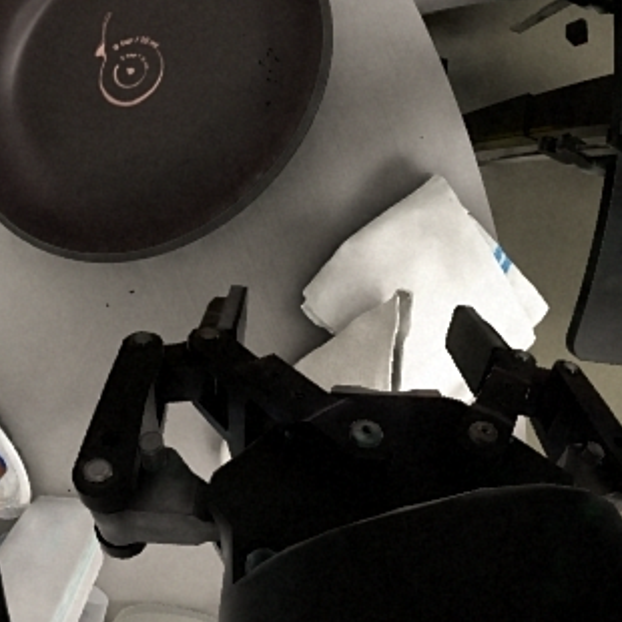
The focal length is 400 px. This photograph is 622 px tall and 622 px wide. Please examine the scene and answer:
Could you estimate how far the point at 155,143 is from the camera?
28.1 centimetres

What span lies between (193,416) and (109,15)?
0.38m

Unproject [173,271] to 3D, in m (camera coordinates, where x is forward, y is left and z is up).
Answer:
(0.319, 0.114, 0.032)

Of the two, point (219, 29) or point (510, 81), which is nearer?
point (219, 29)

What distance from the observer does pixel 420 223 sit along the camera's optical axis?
0.947 ft

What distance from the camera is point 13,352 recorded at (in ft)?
1.09

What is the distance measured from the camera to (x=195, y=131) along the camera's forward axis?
281 mm

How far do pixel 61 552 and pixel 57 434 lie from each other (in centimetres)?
13.4

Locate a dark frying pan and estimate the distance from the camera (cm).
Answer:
[183,19], 25.0 cm

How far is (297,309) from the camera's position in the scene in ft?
1.10

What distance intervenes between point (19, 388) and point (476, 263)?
46.6cm

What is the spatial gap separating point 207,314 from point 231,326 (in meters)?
0.02

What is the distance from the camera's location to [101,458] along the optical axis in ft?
0.22

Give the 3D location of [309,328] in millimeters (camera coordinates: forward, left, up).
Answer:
(341, 1, -15)

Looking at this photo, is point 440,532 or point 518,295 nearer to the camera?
point 440,532

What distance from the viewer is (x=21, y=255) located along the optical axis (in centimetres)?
30.4

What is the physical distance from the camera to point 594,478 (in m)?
0.08

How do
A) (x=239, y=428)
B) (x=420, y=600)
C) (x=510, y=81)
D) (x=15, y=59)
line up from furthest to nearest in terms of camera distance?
(x=510, y=81) → (x=15, y=59) → (x=239, y=428) → (x=420, y=600)
